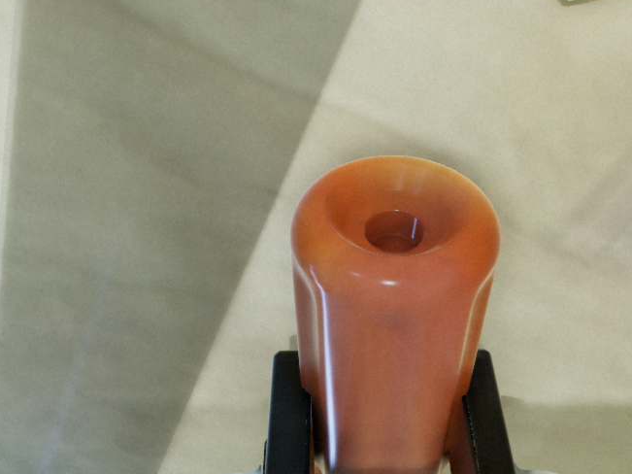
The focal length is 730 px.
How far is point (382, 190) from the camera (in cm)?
10.9
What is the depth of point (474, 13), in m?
0.105
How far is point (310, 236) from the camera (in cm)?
9.9
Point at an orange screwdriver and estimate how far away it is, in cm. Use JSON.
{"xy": [379, 367], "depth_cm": 10.7}
